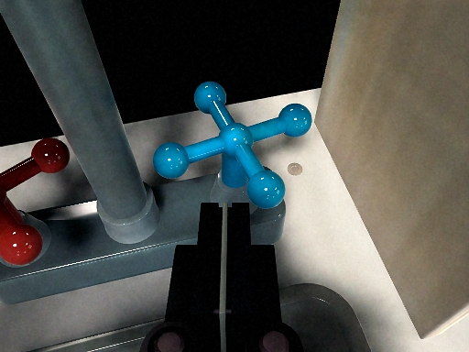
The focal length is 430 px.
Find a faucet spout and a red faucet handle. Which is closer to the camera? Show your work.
Faucet spout: at (38, 30), depth ~ 9.4 cm
Red faucet handle: at (50, 154), depth ~ 14.8 cm
Compare the depths: 9.4 < 14.8
Closer: faucet spout
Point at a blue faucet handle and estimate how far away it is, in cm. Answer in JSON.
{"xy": [260, 182], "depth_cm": 13.7}
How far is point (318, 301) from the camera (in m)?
0.178
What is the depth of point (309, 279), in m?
0.186
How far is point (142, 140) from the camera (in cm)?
23.1
